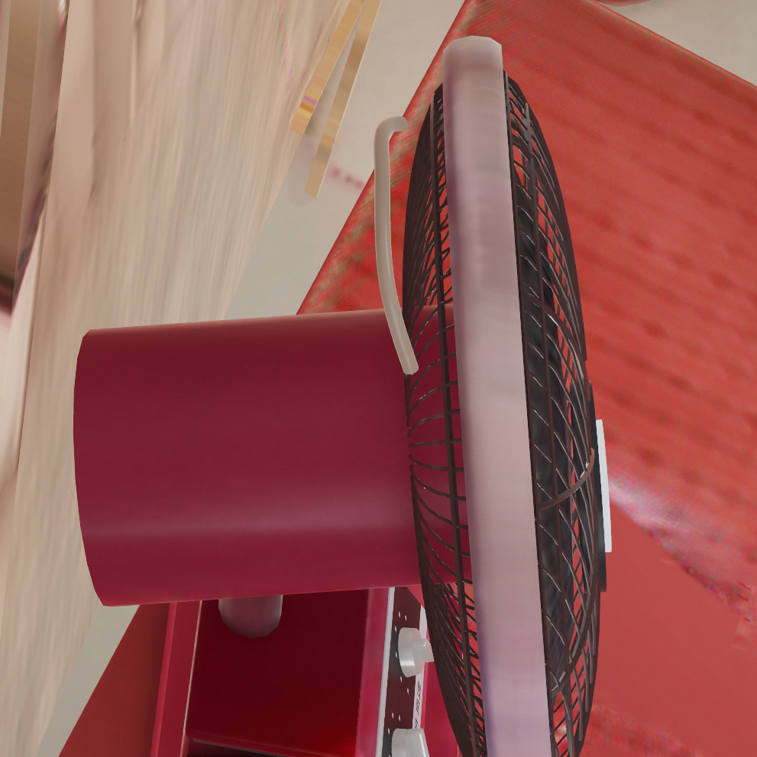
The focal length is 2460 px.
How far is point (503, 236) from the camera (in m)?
0.784
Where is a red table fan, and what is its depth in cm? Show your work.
Position in the image: (405, 450)
Opposite edges: (75, 483), (603, 428)
Size in pixels = sqrt((603 - 75)^2 + (483 - 428)^2) = 531 px
Real size: about 18.7 cm
Depth = focal length * real size / size in pixels = 2460 * 18.7 / 531 = 86.6 cm
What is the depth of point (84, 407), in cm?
87.2
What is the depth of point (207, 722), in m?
0.979
